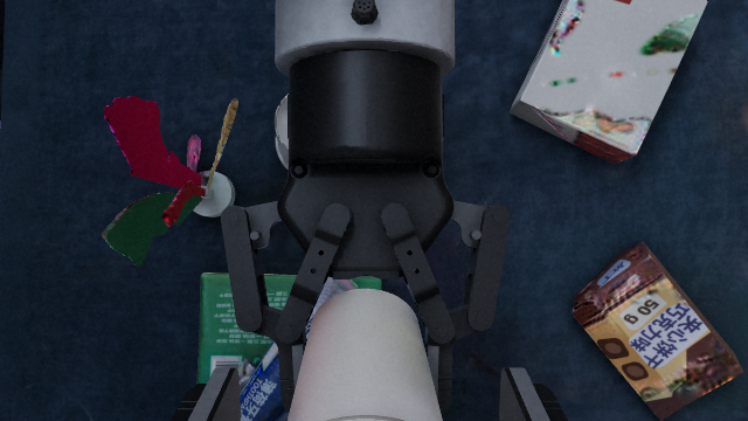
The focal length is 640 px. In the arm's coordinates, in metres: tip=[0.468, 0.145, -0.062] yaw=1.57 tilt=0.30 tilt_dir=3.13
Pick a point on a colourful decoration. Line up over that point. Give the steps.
Colourful decoration: at (137, 142)
Where the gripper would land: (370, 368)
Offset right in the picture ≈ -0.163 m
Offset up in the picture ≈ 0.121 m
Picture right, in the arm's axes = (cos(yaw), sin(yaw)) = (cos(1.57), sin(1.57)) = (0.001, 1.000)
Picture up, in the arm's axes = (-sin(yaw), cos(yaw)) = (-1.000, 0.001)
Move = offset right × picture right + offset up × picture up = -0.163 × (0.001, 1.000) + 0.121 × (-1.000, 0.001) = (-0.121, -0.163) m
New position = tip + move = (0.468, 0.145) + (-0.121, -0.163) = (0.347, -0.018) m
Distance to move = √((-0.121)² + (-0.163)²) = 0.203 m
Lined up before moving (within 0.02 m)? 0.203 ≥ 0.02, so no
